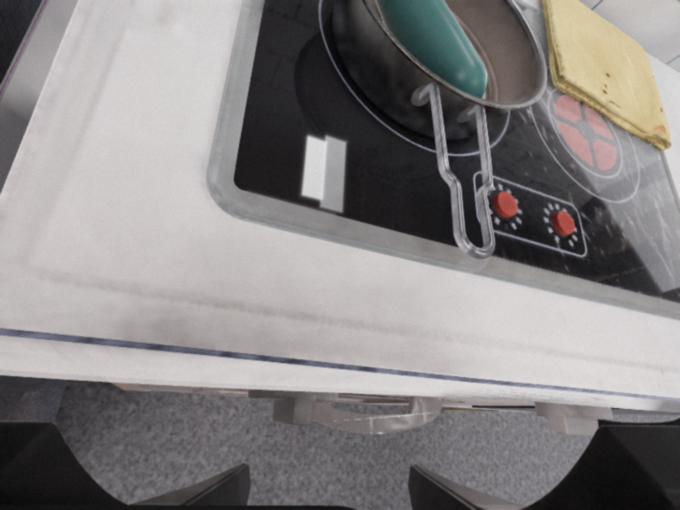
Checking the silver metal pot at (459, 119) against point (68, 64), the farther from the camera turns out to be the silver metal pot at (459, 119).
The yellow cloth at (584, 42) appears at a camera distance of twenty-five centimetres.
Straight-line distance, the silver metal pot at (459, 119) to the yellow cloth at (584, 42): seventeen centimetres.
distance from point (547, 50) to point (272, 162) is roughly twenty-one centimetres
